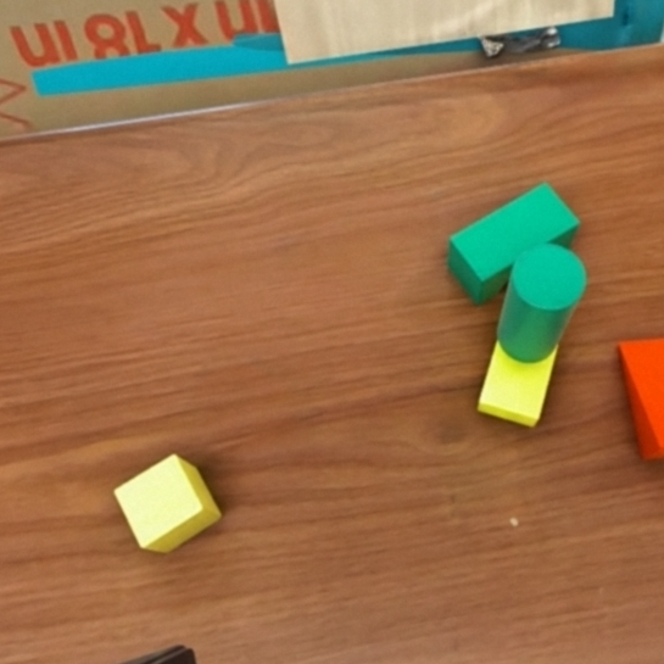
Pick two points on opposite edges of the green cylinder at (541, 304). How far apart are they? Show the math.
True span ≈ 2.9 cm
Edge pixels: (507, 288), (569, 318)
Span in the image = sqrt((569 - 507)^2 + (318 - 288)^2) = 69 px
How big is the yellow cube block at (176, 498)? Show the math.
True span ≈ 3.9 cm
Edge pixels: (131, 526), (204, 482)
Span in the image = sqrt((204 - 131)^2 + (526 - 482)^2) = 85 px
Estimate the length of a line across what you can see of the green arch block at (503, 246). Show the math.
True span ≈ 6.5 cm
Edge pixels: (455, 277), (566, 207)
Span in the image = sqrt((566 - 455)^2 + (277 - 207)^2) = 131 px
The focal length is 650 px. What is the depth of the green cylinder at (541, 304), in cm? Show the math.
Distance from the camera = focal length * true span / span in the image = 650 * 2.9 / 69 = 27.3 cm
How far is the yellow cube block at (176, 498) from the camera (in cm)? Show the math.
Distance from the camera = focal length * true span / span in the image = 650 * 3.9 / 85 = 29.8 cm
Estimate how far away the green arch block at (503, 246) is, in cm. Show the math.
Distance from the camera = focal length * true span / span in the image = 650 * 6.5 / 131 = 32.3 cm
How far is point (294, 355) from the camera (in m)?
0.33
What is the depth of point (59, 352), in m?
0.34
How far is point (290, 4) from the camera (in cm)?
40.5
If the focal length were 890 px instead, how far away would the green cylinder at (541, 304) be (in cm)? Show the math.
Distance from the camera = focal length * true span / span in the image = 890 * 2.9 / 69 = 37.4 cm
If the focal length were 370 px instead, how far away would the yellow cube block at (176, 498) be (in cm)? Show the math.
Distance from the camera = focal length * true span / span in the image = 370 * 3.9 / 85 = 17.0 cm
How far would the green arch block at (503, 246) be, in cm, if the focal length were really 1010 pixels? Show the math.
Distance from the camera = focal length * true span / span in the image = 1010 * 6.5 / 131 = 50.1 cm
